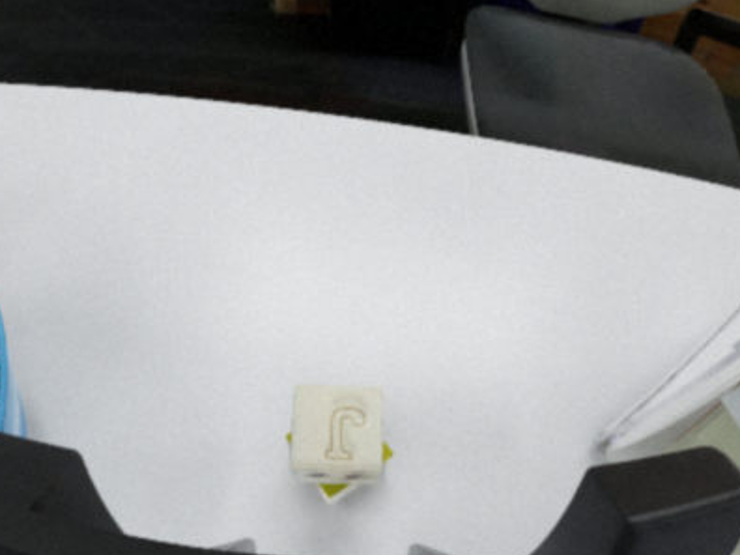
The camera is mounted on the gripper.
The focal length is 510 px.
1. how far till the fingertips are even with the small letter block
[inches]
1.2 inches.
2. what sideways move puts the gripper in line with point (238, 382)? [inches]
1.8 inches left.
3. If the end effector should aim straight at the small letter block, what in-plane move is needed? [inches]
0.1 inches left, 1.3 inches up.
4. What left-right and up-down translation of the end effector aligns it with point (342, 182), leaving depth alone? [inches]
0.0 inches right, 3.3 inches up.
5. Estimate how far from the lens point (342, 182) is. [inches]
11.7 inches.
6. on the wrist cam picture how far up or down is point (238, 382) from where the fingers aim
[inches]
0.3 inches up.
